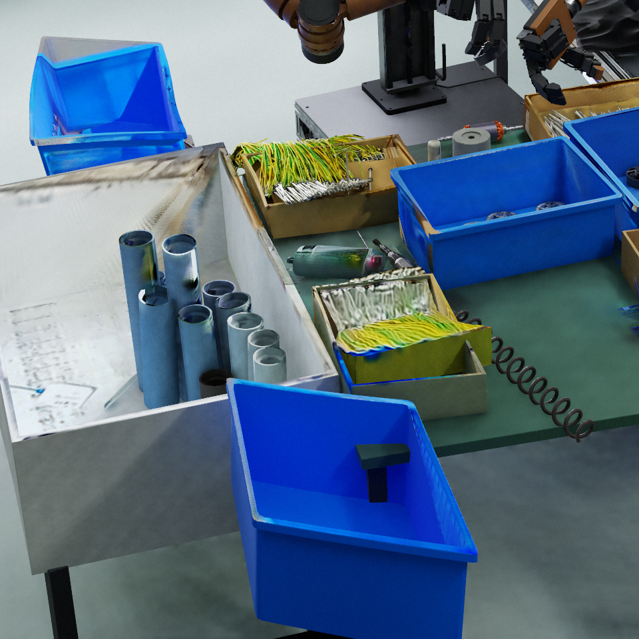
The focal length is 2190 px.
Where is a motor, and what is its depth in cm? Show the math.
Position in the image: (331, 263)
Edges: (287, 259), (384, 265)
Span in pixels = sqrt((384 - 287)**2 + (265 - 259)**2) = 97 px
True span ~ 21.4 cm
Distance from the camera = focal length * true span / span in pixels = 2190 * 21.4 / 97 = 483.2 cm
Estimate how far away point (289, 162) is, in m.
4.857
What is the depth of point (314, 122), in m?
5.676
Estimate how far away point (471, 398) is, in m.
4.111
